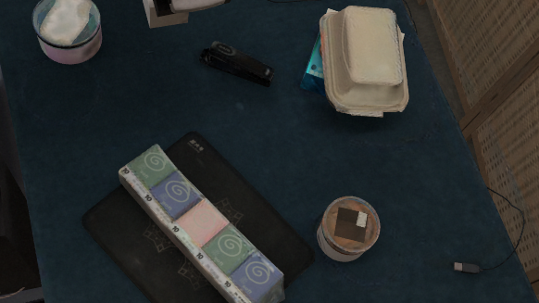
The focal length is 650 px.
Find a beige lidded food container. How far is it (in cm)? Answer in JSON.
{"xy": [375, 57], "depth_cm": 101.4}
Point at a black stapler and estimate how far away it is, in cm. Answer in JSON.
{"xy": [247, 66], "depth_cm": 106.6}
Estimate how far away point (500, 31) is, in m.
1.750
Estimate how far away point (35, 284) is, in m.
1.223
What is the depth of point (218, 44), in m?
1.063
